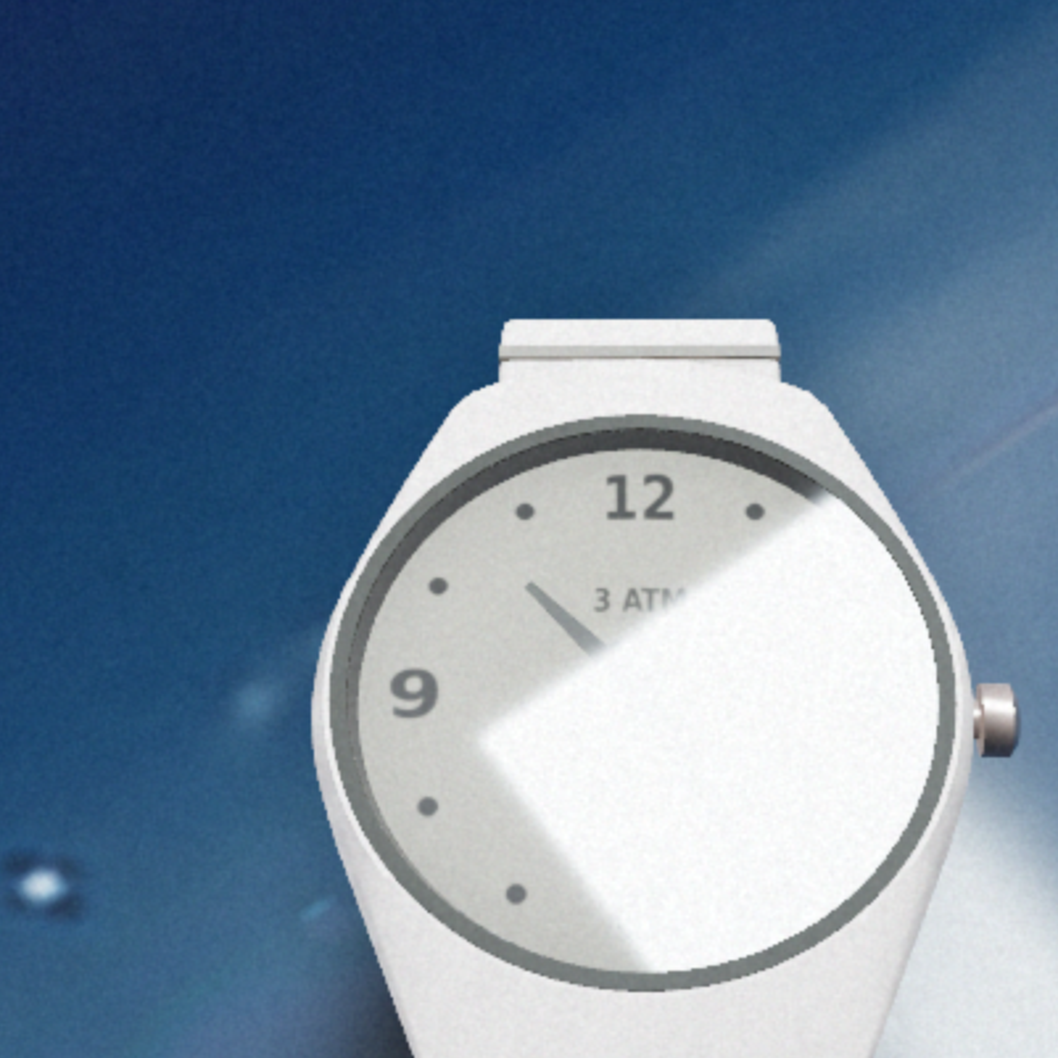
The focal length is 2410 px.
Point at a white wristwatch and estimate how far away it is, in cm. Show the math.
Position in the image: (579, 869)
Edges: (314, 740), (1017, 740)
Size in pixels = 1017 - 314 = 703 px
Real size: about 3.6 cm
Depth = focal length * real size / size in pixels = 2410 * 3.6 / 703 = 12.3 cm
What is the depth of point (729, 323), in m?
0.140
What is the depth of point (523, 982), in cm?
11.4
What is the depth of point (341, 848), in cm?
12.0
